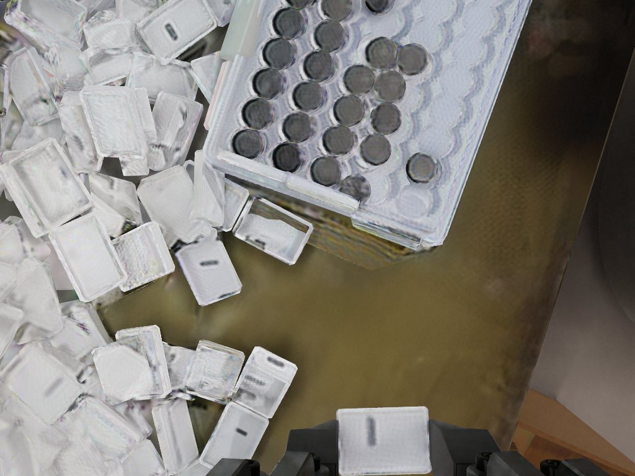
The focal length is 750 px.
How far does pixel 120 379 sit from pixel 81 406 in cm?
1.7

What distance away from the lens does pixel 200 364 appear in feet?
0.944

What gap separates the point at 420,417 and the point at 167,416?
0.111m

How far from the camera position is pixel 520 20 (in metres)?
0.268

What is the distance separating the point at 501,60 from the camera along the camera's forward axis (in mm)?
268

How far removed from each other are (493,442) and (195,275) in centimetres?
14.3

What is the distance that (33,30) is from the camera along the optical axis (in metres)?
0.263

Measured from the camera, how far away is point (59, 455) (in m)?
0.274

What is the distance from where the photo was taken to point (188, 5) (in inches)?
10.78

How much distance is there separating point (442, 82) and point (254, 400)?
0.463 ft

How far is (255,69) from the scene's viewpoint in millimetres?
273

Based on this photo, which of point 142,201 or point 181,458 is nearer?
point 142,201

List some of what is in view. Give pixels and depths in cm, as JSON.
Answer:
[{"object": "round button battery", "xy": [420, 165], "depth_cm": 26.9}, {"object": "white plastic case", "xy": [172, 189], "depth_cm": 26.8}]

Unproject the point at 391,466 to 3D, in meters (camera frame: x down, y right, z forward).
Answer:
(0.066, 0.021, 0.216)

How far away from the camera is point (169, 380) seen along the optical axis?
0.284 metres

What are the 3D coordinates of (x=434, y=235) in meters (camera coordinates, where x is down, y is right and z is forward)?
(-0.001, 0.042, 0.271)

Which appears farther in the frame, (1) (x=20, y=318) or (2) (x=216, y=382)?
(2) (x=216, y=382)

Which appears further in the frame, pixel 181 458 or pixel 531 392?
pixel 531 392
